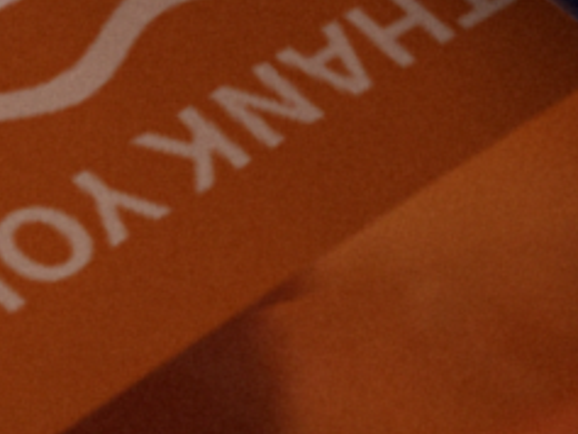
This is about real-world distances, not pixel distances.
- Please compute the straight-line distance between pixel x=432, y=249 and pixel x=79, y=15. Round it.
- 7 cm
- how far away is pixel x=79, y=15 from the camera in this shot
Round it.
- 51 cm
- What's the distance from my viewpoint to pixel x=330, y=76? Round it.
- 53 cm
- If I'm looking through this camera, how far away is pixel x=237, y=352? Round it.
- 52 cm
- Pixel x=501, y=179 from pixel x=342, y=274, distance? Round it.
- 3 cm
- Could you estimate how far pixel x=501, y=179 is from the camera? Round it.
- 54 cm
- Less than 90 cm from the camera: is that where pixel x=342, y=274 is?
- yes
